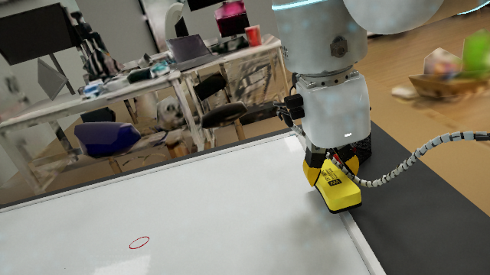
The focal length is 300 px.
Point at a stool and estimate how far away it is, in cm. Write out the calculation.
Pixel: (100, 132)
Opposite edges: (83, 123), (129, 151)
Size in pixels = √((129 − 83)² + (151 − 123)²) = 54 px
True size ≈ 39.2 cm
Depth = focal length × true size / size in pixels = 300 × 39.2 / 54 = 217.8 cm
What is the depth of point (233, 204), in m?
0.582
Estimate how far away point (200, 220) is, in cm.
56.5
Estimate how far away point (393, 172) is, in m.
0.421
